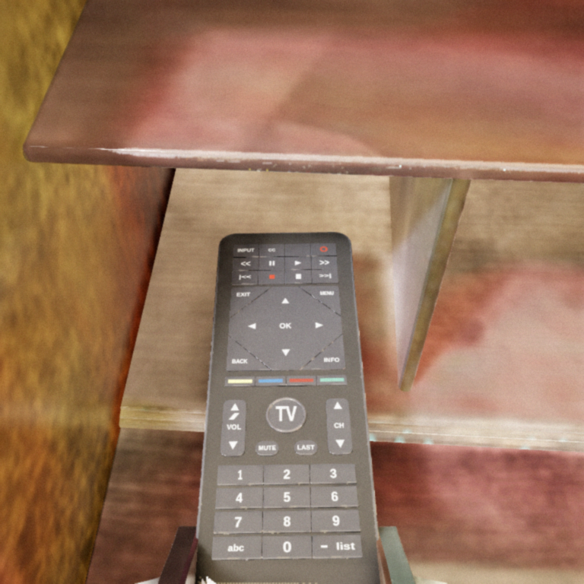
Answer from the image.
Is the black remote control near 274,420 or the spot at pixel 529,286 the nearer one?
black remote control near 274,420
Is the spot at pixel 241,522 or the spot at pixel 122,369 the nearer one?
spot at pixel 241,522
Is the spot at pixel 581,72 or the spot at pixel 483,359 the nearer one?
spot at pixel 581,72
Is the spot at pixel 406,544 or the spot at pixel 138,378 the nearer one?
spot at pixel 406,544
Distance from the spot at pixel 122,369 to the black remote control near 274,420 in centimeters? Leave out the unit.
10.3
